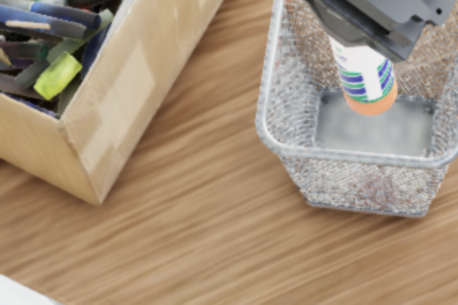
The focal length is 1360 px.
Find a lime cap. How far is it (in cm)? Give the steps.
Location: (57, 72)
Edge pixels: (40, 93), (74, 59)
Size in pixels = √((74 - 40)² + (93 - 59)²) = 48 px
True size ≈ 2.6 cm
Distance from the camera = focal length × true size / size in pixels = 1360 × 2.6 / 48 = 73.7 cm
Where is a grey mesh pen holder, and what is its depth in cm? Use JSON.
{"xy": [404, 142], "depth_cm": 75.5}
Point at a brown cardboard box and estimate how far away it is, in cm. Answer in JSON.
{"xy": [134, 73], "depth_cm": 71.3}
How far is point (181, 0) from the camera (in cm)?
73.5
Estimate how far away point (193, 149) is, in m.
0.761
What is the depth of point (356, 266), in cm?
72.9
